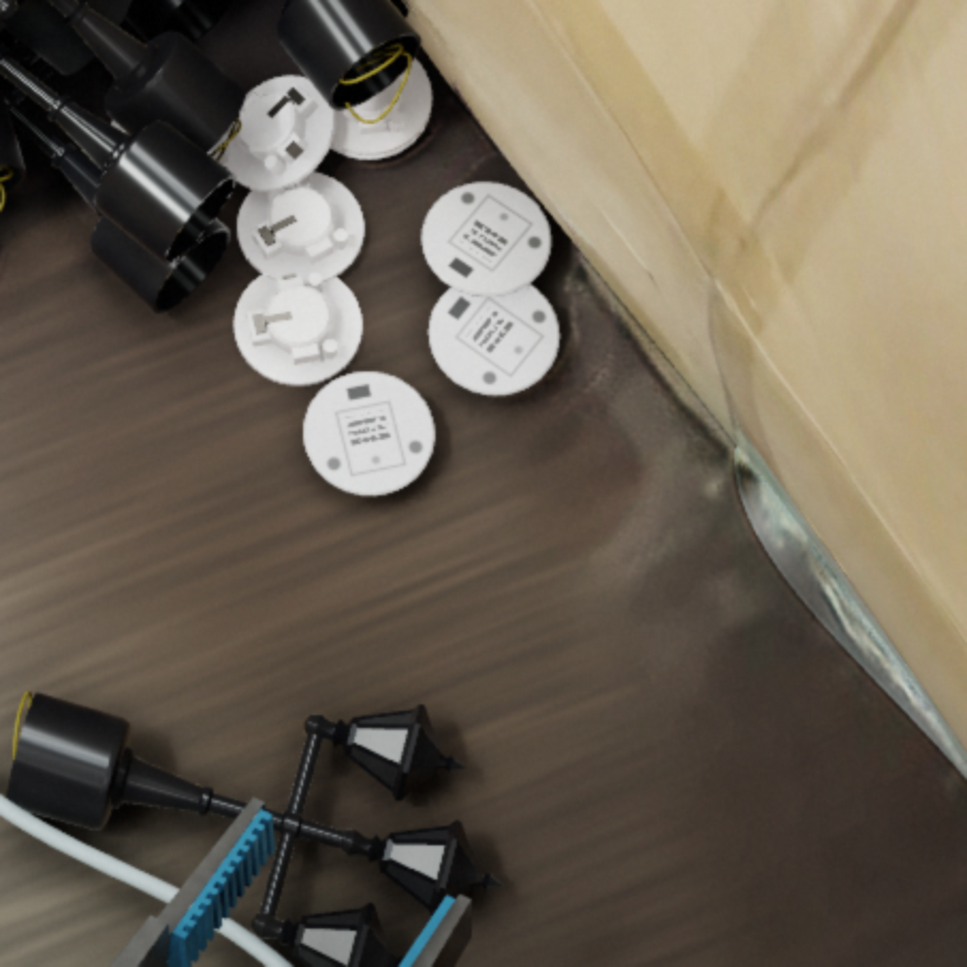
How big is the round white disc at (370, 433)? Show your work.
Actual size ~ 3.9 cm
Edges: (303, 433), (435, 433)
Apparent size = 435 - 303 = 132 px
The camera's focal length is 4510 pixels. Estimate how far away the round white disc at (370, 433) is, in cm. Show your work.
Distance from the camera = focal length * actual size / apparent size = 4510 * 3.9 / 132 = 133.2 cm
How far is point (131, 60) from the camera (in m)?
1.356
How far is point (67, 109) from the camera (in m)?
1.348
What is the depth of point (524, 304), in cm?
135.8
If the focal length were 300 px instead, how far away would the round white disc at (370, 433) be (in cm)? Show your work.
Distance from the camera = focal length * actual size / apparent size = 300 * 3.9 / 132 = 8.9 cm
